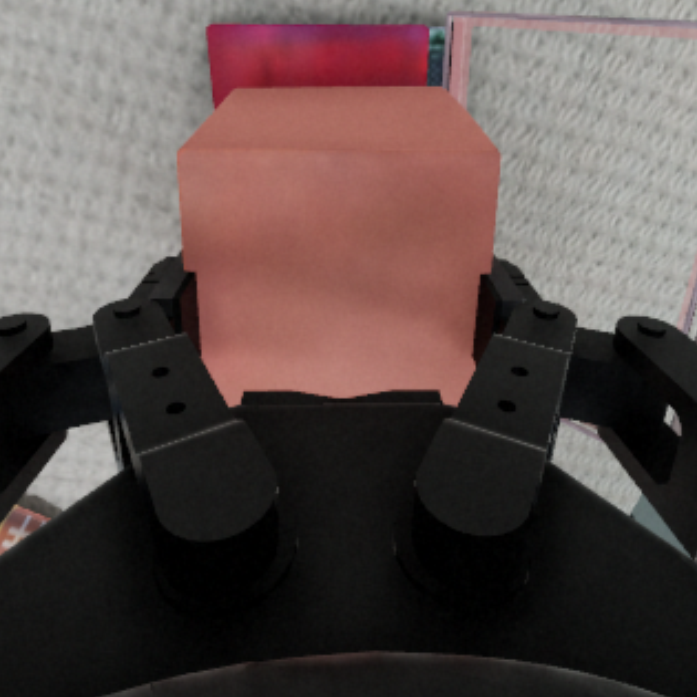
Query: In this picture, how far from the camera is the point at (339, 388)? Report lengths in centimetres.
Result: 14.3 cm
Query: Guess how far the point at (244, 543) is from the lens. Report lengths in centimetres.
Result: 5.9 cm
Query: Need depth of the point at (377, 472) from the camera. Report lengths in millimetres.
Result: 76 mm
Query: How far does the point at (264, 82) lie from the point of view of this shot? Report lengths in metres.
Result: 0.165 m
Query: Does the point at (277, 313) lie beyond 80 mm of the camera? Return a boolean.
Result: true
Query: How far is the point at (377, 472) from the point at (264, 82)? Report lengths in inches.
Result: 5.4 in
